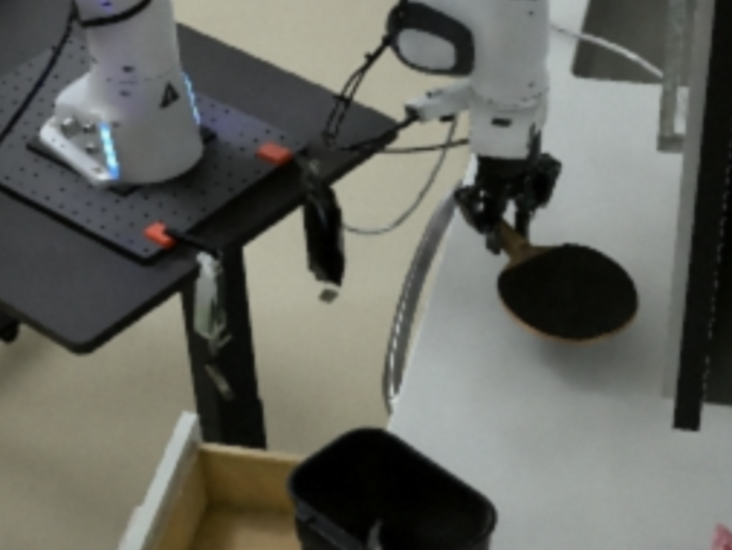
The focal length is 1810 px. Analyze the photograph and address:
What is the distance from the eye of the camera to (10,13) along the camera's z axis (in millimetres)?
2702

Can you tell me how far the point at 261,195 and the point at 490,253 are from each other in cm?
30.6

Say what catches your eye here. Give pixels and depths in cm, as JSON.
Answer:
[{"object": "black ping pong paddle", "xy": [539, 282], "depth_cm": 208.2}]

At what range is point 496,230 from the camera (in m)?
2.111

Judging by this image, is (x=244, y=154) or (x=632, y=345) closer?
(x=632, y=345)

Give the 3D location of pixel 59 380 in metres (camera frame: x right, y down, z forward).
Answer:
(-0.577, 0.199, 3.394)

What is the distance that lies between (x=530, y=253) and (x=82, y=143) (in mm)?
618

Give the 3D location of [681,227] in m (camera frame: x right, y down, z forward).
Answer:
(0.213, -0.032, 1.232)

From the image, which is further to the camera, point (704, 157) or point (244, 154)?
point (244, 154)

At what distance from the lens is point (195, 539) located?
2.107 meters

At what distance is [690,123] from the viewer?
117.9 centimetres

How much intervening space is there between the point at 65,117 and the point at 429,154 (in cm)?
165.9

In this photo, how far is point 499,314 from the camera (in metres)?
2.148

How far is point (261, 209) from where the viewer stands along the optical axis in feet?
7.521

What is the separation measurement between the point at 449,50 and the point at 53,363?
5.499 ft

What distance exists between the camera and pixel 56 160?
2.357m

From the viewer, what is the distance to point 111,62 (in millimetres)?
2217

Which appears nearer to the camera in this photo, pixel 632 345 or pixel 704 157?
pixel 704 157
